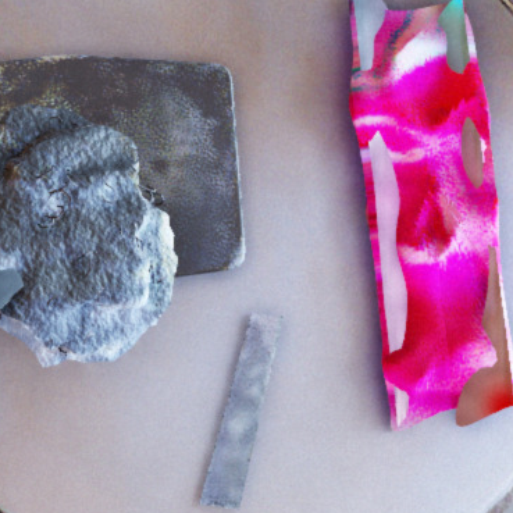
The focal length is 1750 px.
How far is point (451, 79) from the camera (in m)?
0.93
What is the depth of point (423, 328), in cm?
88.1
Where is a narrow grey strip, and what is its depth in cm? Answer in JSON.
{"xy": [262, 352], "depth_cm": 87.3}
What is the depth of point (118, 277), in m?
0.80
